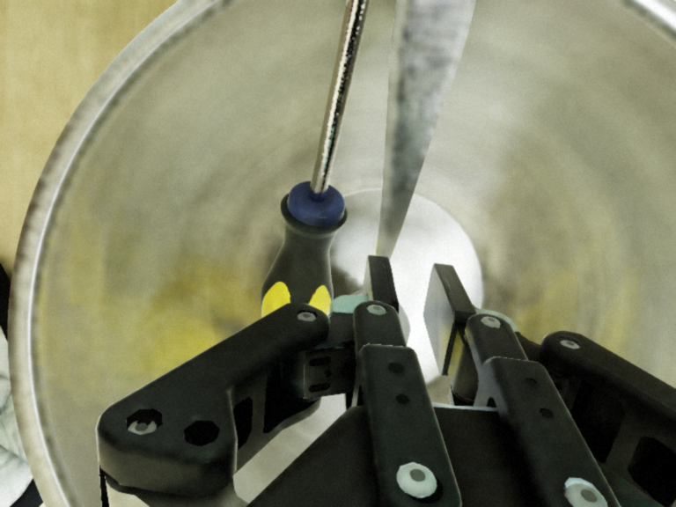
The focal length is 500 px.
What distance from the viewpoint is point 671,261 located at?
176 mm

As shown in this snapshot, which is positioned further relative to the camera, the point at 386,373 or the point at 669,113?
the point at 669,113

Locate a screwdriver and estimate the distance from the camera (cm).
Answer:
(310, 201), 16.9 cm

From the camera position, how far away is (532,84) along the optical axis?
0.585 feet

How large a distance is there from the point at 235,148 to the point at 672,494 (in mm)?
171

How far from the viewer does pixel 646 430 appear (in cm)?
10.5

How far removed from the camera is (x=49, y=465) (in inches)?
5.02

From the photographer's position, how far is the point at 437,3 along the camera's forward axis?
12.9 cm

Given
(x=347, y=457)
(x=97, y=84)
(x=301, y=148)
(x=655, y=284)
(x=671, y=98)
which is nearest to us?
(x=347, y=457)

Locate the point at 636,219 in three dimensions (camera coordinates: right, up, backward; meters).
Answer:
(0.111, 0.013, -0.185)

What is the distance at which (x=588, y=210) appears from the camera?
0.20 m

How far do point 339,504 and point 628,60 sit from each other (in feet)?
0.47

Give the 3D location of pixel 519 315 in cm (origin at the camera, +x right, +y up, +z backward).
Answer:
(8.6, -2.9, -23.5)

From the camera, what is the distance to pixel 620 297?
7.81 inches

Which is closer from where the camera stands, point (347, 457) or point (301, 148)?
point (347, 457)

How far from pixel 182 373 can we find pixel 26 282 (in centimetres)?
5.9

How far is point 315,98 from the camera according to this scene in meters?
0.20

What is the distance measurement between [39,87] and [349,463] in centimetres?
23.8
